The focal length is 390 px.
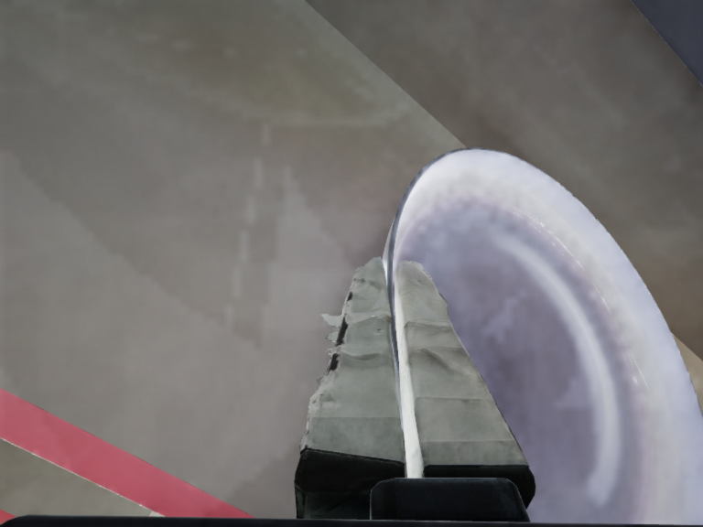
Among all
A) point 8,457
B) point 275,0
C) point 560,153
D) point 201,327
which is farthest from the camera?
point 8,457

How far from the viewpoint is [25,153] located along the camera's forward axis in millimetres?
122

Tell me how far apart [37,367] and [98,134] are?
8.1 centimetres

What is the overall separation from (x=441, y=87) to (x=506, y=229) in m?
0.107

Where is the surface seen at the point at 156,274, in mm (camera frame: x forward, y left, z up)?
(128, 64, -3)

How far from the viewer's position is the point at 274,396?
0.131 m

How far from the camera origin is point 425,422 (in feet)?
0.225

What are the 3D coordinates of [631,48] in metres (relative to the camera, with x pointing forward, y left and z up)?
(0.205, -0.148, 0.114)

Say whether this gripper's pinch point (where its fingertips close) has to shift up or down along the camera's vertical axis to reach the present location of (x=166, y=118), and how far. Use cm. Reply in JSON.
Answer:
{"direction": "up", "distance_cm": 5.9}

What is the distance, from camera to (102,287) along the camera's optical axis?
11.8 centimetres

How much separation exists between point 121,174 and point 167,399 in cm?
7.9

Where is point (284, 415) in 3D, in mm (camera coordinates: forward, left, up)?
(130, 23, -51)

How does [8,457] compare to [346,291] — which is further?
[8,457]

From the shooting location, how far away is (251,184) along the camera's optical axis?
16.3 cm

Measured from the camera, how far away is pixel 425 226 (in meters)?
0.175

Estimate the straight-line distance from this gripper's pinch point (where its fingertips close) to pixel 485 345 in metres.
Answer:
0.066

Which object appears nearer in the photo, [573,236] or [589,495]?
[589,495]

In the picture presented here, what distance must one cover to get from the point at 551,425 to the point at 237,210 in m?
0.159

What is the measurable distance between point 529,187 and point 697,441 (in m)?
0.149

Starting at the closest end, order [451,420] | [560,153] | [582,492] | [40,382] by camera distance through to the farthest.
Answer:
[451,420] < [40,382] < [582,492] < [560,153]

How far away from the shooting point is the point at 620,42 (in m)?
0.205

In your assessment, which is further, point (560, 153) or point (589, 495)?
point (560, 153)

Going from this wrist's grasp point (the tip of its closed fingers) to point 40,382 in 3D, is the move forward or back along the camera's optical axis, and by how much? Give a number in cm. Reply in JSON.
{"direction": "back", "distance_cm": 2.8}

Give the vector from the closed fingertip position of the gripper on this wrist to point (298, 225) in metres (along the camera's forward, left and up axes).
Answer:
(0.039, 0.035, 0.017)

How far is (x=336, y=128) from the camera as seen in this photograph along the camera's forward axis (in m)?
0.208

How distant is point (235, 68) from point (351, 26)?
9.9 centimetres

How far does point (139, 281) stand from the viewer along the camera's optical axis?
12.4 centimetres
